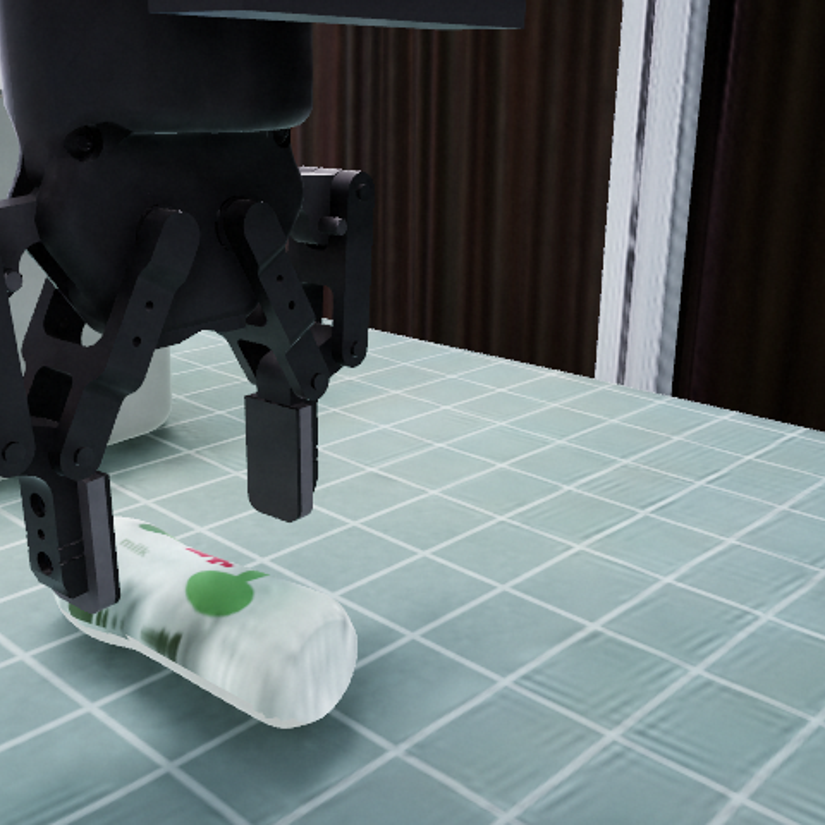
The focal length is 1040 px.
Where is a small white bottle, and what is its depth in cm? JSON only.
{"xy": [191, 628], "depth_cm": 28.9}
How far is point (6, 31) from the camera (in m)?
0.234
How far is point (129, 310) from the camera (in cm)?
24.6
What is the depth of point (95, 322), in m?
0.260
